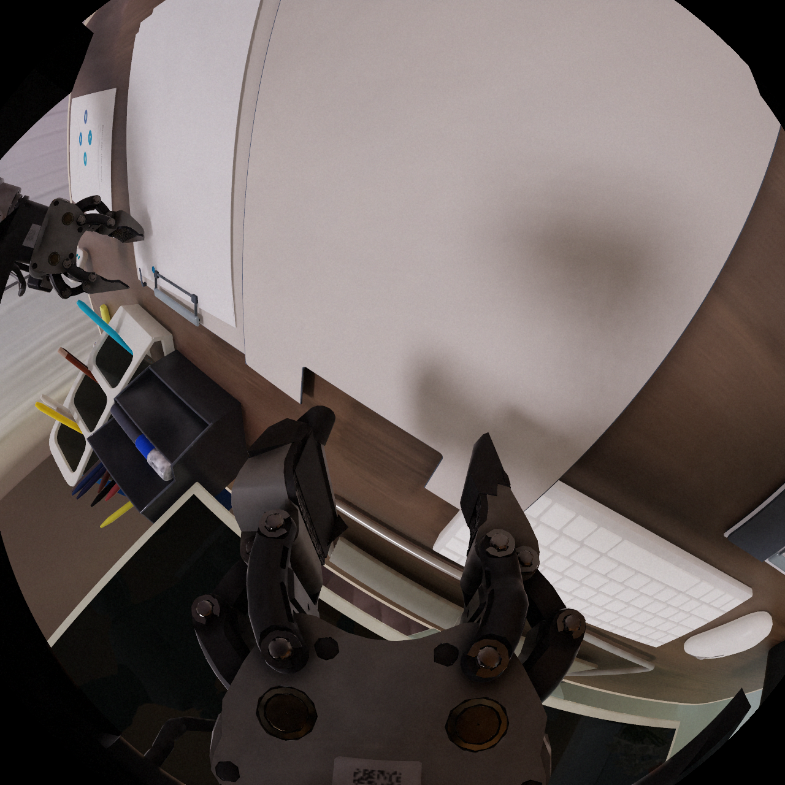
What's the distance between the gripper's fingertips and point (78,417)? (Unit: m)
It's 0.432 m.
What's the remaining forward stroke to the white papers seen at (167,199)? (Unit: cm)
16.8 cm more.
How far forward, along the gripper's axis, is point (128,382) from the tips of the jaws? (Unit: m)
Close to 0.141 m.
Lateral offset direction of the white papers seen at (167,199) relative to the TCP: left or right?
Left for the white papers seen at (167,199).
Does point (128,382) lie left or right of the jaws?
I'm going with left.
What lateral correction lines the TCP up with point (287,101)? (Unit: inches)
Approximately 2.5 in left.
